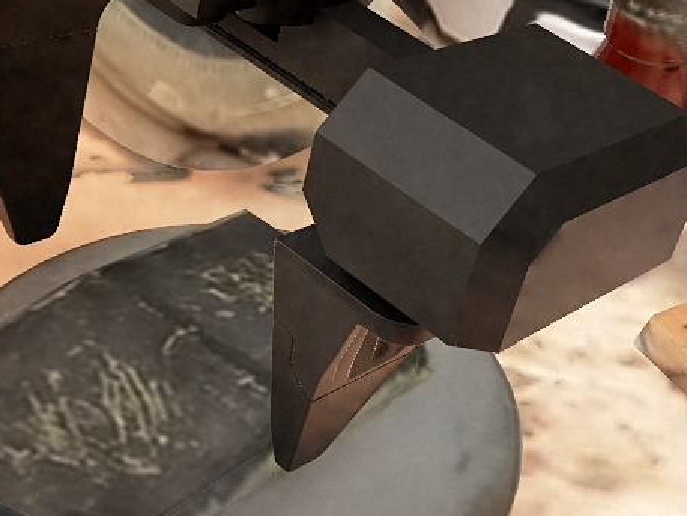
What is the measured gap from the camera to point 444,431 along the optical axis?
316mm

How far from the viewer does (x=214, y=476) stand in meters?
0.284

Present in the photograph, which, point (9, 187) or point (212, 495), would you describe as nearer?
point (212, 495)

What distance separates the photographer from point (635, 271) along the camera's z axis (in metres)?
0.227

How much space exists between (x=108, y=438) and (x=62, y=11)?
0.303 feet

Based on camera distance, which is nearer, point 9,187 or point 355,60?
point 355,60

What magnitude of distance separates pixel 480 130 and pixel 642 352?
0.571ft

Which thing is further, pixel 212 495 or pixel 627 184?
pixel 212 495

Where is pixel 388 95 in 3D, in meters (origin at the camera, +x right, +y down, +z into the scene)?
(0.007, -0.024, 0.206)

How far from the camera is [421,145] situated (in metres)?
0.201

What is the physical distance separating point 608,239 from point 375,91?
0.043 metres

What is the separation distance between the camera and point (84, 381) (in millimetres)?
301

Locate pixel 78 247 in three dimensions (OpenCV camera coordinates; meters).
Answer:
(-0.067, -0.003, 0.354)

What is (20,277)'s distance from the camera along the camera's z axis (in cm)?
34.2

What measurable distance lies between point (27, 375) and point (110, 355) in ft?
0.060

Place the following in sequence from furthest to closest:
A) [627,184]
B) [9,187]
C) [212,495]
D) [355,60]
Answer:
[9,187]
[212,495]
[355,60]
[627,184]

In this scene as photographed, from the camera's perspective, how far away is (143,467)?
11.17 inches

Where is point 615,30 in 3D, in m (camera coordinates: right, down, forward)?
(0.069, -0.057, 0.344)

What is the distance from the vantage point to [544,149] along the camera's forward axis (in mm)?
200

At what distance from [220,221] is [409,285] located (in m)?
0.153

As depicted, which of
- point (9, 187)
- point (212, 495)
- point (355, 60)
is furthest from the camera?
point (9, 187)

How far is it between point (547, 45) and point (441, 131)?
0.041 meters

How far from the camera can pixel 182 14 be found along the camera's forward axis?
242 mm
